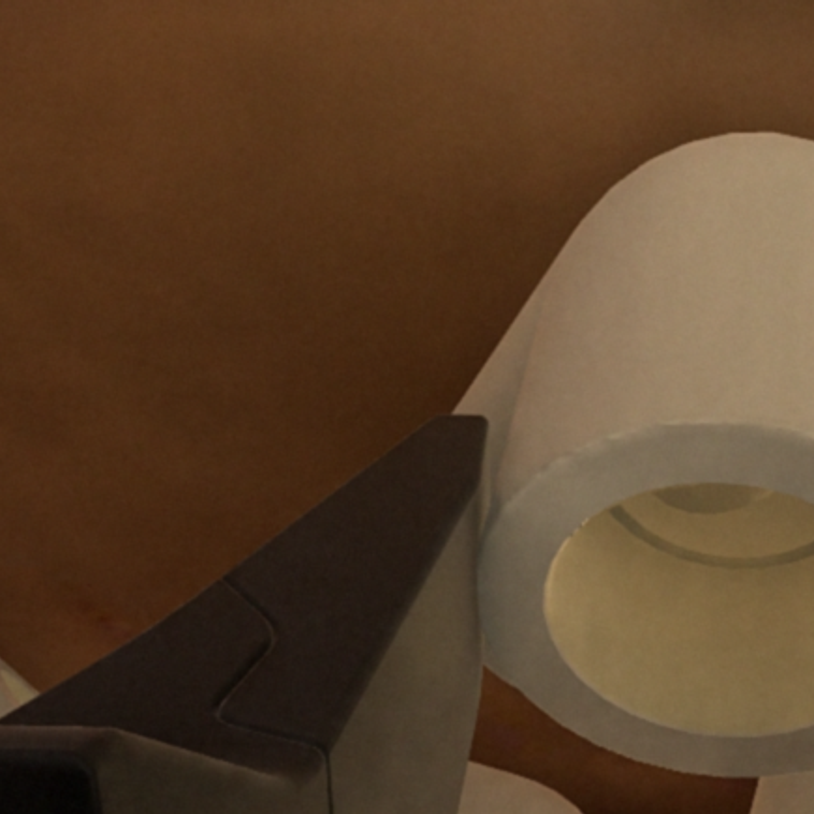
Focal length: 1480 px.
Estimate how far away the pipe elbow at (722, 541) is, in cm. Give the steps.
Actual span ≈ 4.7 cm
Edge pixels: (679, 146), (748, 776)
Span in the image = sqrt((748 - 679)^2 + (776 - 146)^2) = 634 px
Distance = focal length * actual span / span in the image = 1480 * 4.7 / 634 = 11.0 cm
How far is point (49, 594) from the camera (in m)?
0.17
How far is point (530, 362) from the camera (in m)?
0.11
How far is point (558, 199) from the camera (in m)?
0.15
